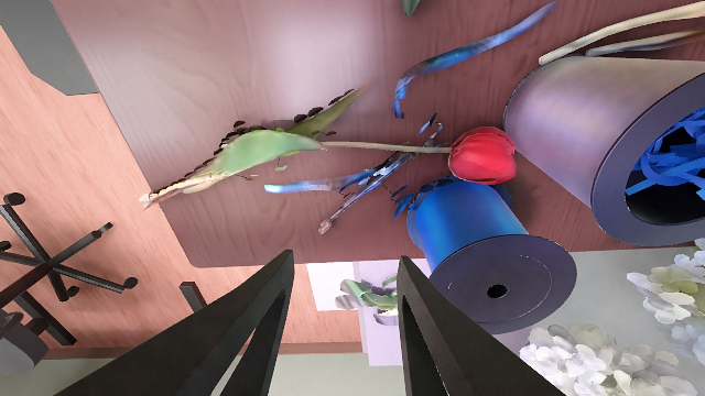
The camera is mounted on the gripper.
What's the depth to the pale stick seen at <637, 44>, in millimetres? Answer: 175 mm
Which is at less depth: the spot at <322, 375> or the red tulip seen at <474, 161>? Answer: The red tulip seen at <474, 161>
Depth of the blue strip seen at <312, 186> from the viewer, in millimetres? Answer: 241 mm
